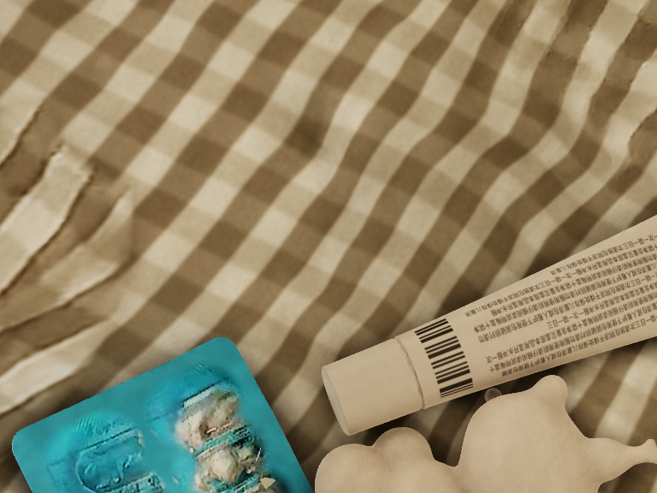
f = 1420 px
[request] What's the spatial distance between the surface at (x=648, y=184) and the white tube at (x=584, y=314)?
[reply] 4.7 centimetres
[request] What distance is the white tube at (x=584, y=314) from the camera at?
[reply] 37.2 centimetres
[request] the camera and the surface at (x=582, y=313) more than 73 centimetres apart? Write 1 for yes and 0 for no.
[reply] 0
